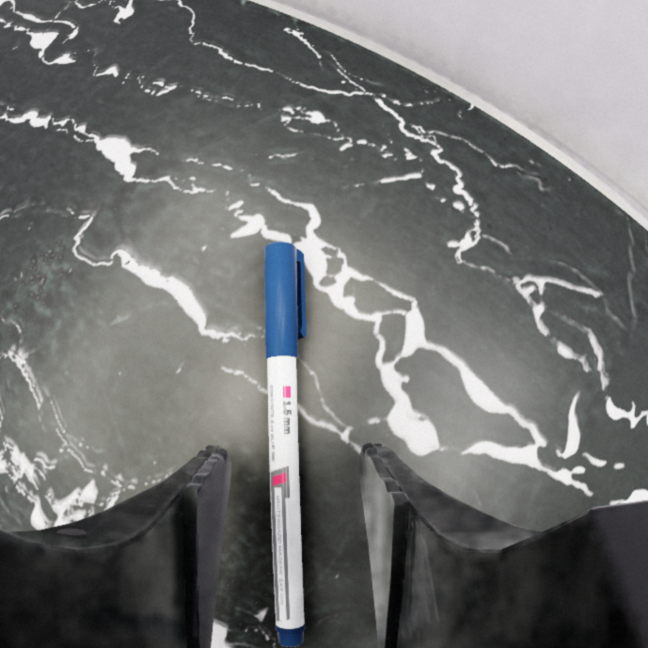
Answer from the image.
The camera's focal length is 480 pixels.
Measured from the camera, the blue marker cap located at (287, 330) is 6.3 inches away.
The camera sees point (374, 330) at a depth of 6.8 inches.
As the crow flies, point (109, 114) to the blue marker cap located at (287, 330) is 5.3 inches.
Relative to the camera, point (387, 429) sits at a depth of 6.5 inches.
